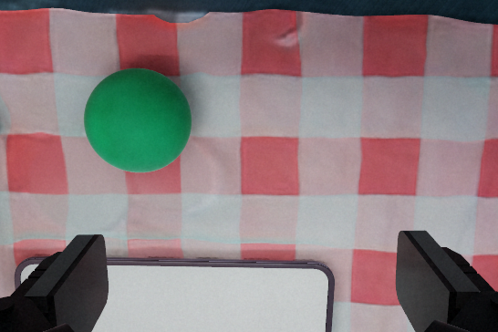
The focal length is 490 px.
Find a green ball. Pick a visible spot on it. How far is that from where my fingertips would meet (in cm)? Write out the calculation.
Where the fingertips would meet: at (251, 253), depth ≈ 15.1 cm
Green ball: at (125, 125), depth ≈ 27.1 cm
Forward = object depth − fingertip depth = 27.1 − 15.1 = 12.0 cm
Right of the fingertips ≈ -6.7 cm
Down from the fingertips ≈ -4.3 cm
Distance = √(forward² + right² + down²) = √(12.0² + (-6.7)² + (-4.3)²) = 14.4 cm
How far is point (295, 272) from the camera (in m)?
0.35
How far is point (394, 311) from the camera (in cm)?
35.4
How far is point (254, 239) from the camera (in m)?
0.35
